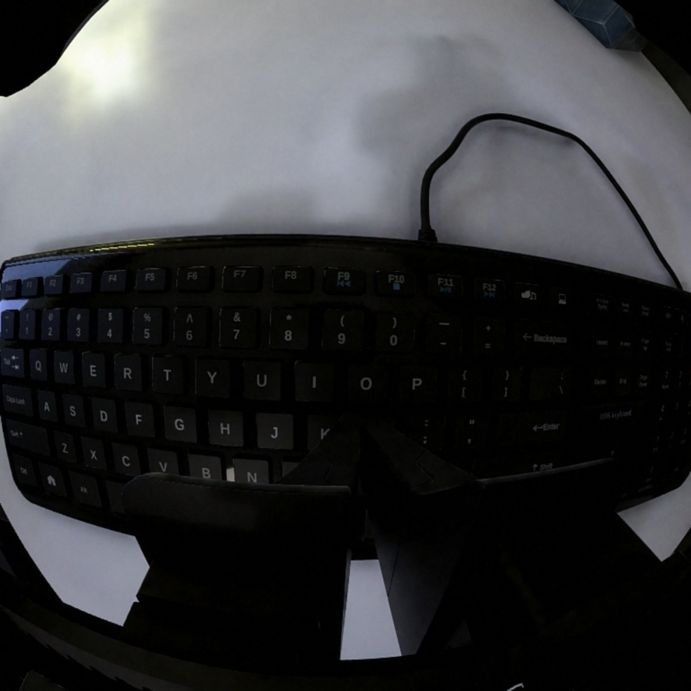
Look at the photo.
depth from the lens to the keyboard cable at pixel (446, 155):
13 cm
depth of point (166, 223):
14 cm
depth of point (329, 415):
12 cm
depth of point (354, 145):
15 cm
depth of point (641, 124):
17 cm
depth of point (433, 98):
16 cm
